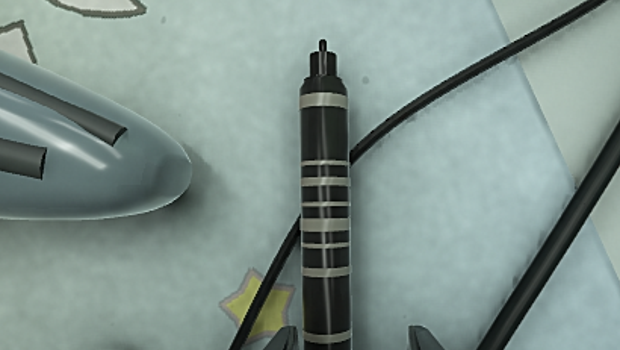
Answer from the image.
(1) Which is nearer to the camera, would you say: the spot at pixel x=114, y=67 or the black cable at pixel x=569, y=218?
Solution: the black cable at pixel x=569, y=218
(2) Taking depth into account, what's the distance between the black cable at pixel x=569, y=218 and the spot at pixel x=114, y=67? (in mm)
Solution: 132 mm
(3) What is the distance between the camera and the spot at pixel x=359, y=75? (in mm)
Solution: 121 mm
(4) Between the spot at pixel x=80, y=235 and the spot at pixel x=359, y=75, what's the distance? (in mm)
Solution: 91 mm
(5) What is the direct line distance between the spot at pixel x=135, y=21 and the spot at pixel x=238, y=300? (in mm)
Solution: 84 mm
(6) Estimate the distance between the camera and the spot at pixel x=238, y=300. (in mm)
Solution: 121 mm
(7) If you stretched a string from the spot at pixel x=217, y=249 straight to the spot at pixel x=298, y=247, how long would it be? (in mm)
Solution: 23 mm
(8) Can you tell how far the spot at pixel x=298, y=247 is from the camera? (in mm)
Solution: 119 mm
